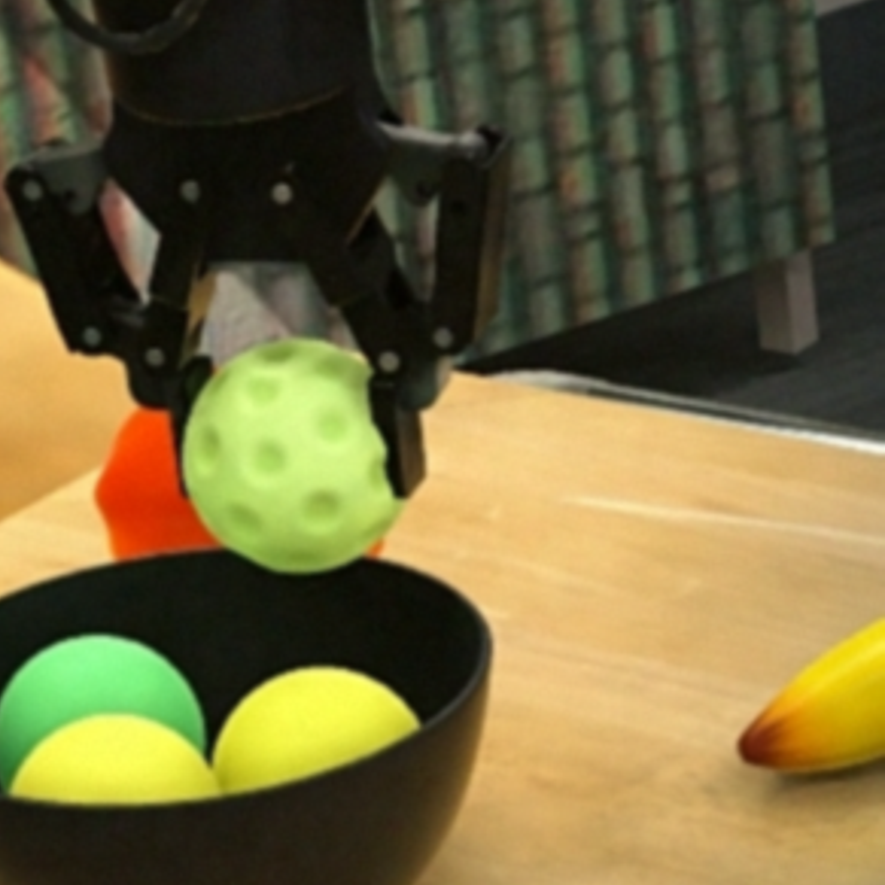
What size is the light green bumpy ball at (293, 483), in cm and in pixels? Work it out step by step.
True span ≈ 6.5 cm
Edge pixels: (258, 347), (316, 571)
Apparent span = √((316 - 258)² + (571 - 347)²) = 231 px
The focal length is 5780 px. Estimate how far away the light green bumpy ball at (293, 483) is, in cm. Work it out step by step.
Distance from the camera = focal length × true span / apparent span = 5780 × 6.5 / 231 = 162.6 cm
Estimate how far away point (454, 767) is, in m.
1.56
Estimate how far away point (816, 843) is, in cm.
158.6
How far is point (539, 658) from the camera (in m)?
1.72
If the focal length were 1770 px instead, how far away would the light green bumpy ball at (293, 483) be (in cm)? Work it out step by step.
Distance from the camera = focal length × true span / apparent span = 1770 × 6.5 / 231 = 49.8 cm
